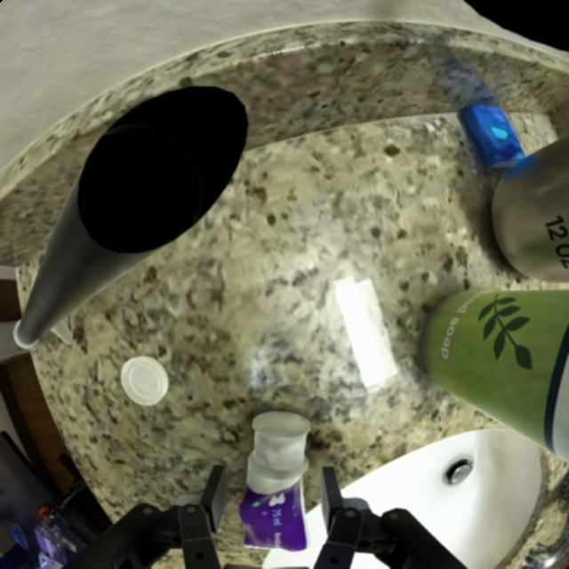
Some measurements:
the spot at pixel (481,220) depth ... 157 mm
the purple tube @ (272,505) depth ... 124 mm
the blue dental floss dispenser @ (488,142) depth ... 141 mm
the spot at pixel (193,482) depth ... 152 mm
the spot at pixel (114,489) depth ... 151 mm
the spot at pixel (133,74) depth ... 83 mm
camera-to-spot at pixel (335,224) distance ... 157 mm
